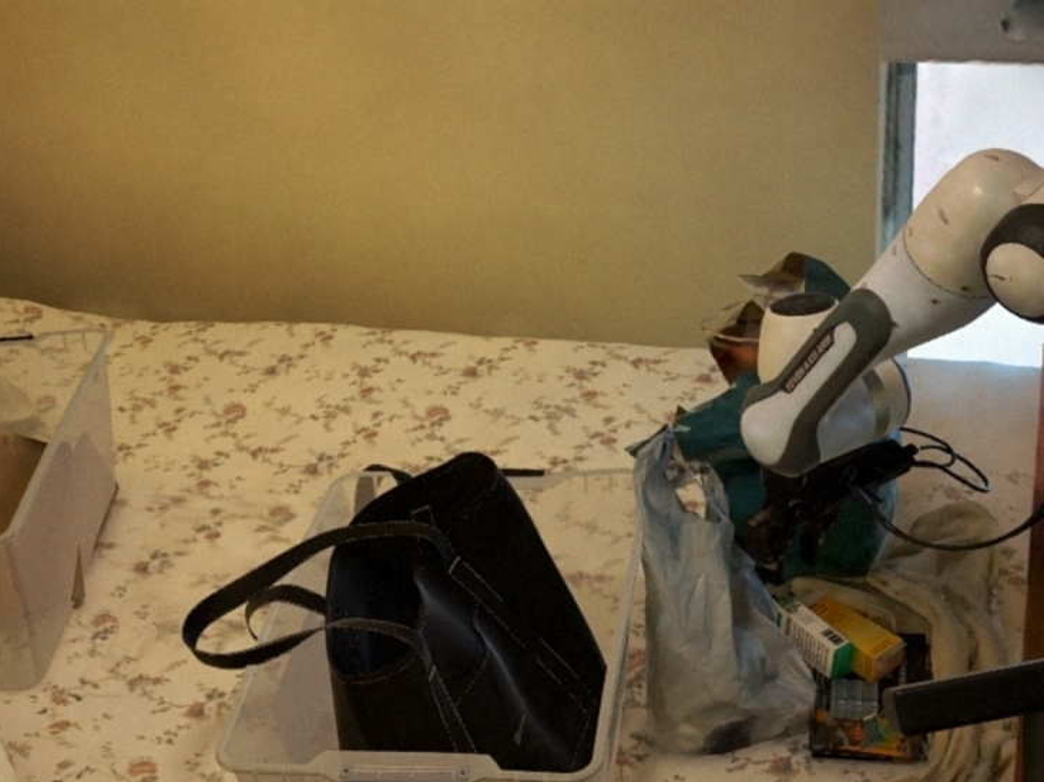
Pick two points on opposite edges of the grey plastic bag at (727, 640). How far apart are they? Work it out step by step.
Actual size ≈ 32.6 cm
Opposite edges: (718, 477), (734, 752)
Size in the image = √((734 - 718)² + (752 - 477)²) = 275 px
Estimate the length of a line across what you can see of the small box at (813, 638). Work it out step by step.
Actual size ≈ 10.8 cm
Opposite edges: (777, 608), (851, 670)
Size in the image = √((851 - 777)² + (670 - 608)²) = 97 px
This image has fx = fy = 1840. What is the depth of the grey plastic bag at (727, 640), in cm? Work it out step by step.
Distance = focal length × actual size / size in the image = 1840 × 32.6 / 275 = 218.1 cm
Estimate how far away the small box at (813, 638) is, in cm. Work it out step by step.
Distance = focal length × actual size / size in the image = 1840 × 10.8 / 97 = 204.9 cm
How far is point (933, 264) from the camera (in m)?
1.648
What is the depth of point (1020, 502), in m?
2.392
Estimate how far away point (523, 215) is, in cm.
314.5
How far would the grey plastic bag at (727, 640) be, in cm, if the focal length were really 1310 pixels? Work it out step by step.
Distance = focal length × actual size / size in the image = 1310 × 32.6 / 275 = 155.3 cm
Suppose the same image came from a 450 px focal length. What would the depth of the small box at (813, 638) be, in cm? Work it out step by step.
Distance = focal length × actual size / size in the image = 450 × 10.8 / 97 = 50.1 cm
